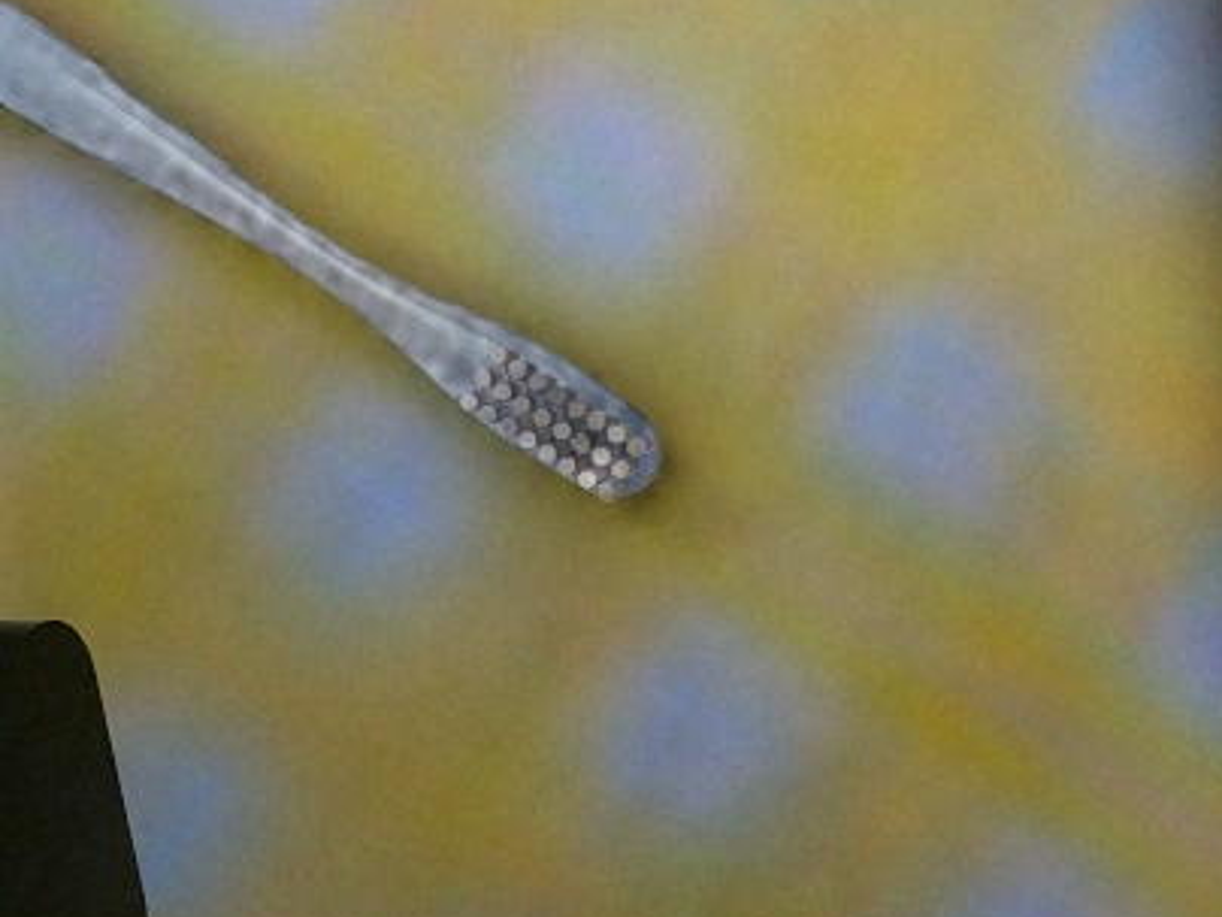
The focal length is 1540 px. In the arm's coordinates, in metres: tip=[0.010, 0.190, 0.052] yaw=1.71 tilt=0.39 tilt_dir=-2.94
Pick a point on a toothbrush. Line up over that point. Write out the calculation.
Toothbrush: at (131, 134)
Spot straight below the gripper: (900, 480)
Gap right in the picture ≈ -0.103 m
Gap up in the picture ≈ 0.047 m
Picture right, in the arm's axes = (cos(yaw), sin(yaw)) = (cos(1.71), sin(1.71)) = (-0.139, 0.990)
Picture up, in the arm's axes = (-sin(yaw), cos(yaw)) = (-0.990, -0.139)
Move = gap right × picture right + gap up × picture up = -0.103 × (-0.139, 0.990) + 0.047 × (-0.990, -0.139) = (-0.032, -0.109) m
Target = tip + move = (0.010, 0.190) + (-0.032, -0.109) = (-0.022, 0.081) m
Length of the move = √((-0.032)² + (-0.109)²) = 0.114 m
Lined up before moving (within 0.02 m)? 0.114 ≥ 0.02, so no
